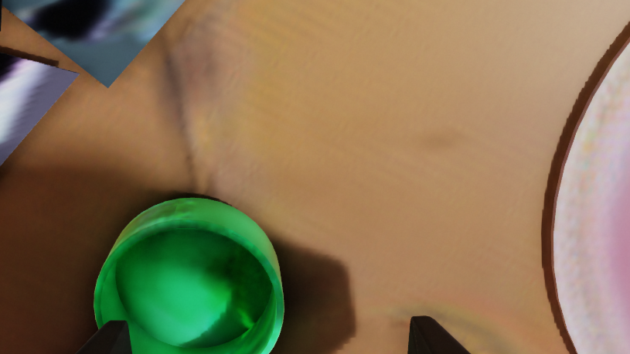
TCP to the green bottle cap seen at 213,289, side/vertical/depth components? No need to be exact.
Left 1 cm, up 0 cm and forward 1 cm.
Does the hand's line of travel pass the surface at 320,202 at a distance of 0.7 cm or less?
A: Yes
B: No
B: No
